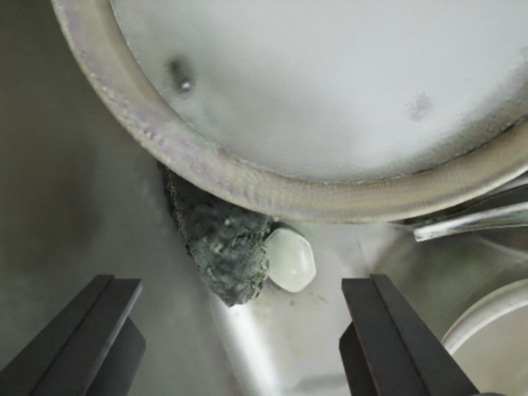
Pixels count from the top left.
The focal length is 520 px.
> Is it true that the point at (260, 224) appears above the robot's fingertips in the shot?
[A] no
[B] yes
B
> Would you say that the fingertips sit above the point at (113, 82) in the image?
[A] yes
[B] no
B
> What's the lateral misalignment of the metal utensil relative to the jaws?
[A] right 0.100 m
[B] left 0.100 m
A
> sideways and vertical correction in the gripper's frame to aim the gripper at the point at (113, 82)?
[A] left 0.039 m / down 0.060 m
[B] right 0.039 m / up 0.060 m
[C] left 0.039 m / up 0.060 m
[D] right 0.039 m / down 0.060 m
C
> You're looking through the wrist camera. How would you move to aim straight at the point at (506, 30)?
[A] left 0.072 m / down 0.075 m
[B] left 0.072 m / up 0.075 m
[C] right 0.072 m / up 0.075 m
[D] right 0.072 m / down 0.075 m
C
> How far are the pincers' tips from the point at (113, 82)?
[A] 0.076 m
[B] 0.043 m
A
